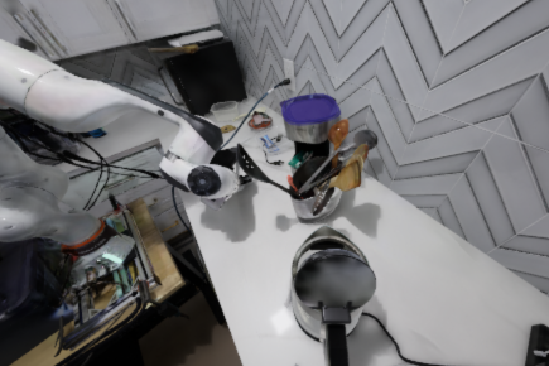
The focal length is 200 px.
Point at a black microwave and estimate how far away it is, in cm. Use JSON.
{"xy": [205, 87], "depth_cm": 109.6}
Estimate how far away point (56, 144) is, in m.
1.017
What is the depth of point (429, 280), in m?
0.486
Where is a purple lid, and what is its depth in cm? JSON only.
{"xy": [316, 111], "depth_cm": 59.8}
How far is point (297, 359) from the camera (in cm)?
41.3
